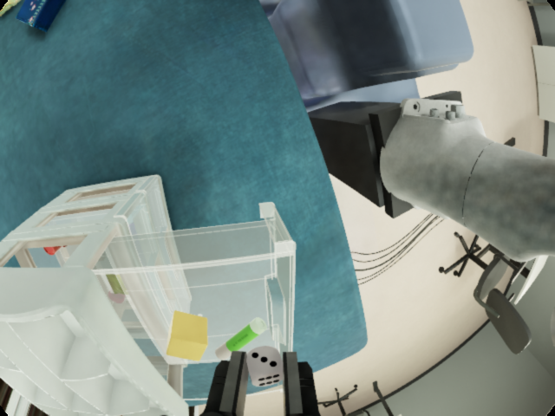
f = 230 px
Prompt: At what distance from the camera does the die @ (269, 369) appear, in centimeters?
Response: The range from the camera to the die @ (269, 369) is 9.6 cm.

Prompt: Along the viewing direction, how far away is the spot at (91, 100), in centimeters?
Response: In camera coordinates, the spot at (91, 100) has a depth of 20.5 cm.

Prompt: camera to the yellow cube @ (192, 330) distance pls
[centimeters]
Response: The photo places the yellow cube @ (192, 330) at a depth of 17.9 cm.

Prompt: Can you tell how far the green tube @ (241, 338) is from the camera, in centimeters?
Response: The camera is separated from the green tube @ (241, 338) by 20.6 cm.

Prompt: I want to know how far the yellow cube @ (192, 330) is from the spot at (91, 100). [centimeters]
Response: Straight-line distance, the yellow cube @ (192, 330) to the spot at (91, 100): 28.9 cm.

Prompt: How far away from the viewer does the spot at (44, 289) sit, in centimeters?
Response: The range from the camera to the spot at (44, 289) is 7.5 cm.

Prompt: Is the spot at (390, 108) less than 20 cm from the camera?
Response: No.

